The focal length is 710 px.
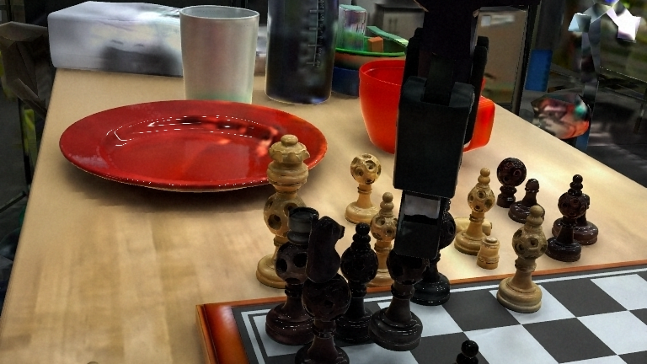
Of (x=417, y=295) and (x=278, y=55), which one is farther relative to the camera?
(x=278, y=55)

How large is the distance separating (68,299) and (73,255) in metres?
0.06

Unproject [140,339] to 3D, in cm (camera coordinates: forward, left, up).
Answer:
(42.5, 11.0, -9.4)

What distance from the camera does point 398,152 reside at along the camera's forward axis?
291 millimetres

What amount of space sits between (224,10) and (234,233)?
42.6cm

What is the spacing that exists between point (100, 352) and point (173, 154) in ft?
1.06

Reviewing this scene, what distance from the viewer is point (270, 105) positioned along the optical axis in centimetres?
91.1

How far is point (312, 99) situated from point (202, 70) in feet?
0.51

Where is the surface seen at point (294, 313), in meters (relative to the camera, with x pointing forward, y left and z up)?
(0.397, 0.016, -0.074)

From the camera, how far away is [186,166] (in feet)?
2.23

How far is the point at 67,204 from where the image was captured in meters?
0.59

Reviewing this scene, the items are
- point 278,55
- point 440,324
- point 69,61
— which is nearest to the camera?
point 440,324

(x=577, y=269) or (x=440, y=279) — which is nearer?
(x=440, y=279)

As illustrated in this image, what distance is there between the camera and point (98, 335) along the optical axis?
425 millimetres

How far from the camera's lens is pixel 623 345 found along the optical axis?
41.6 centimetres

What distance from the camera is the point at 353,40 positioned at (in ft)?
3.30

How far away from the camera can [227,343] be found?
0.40m
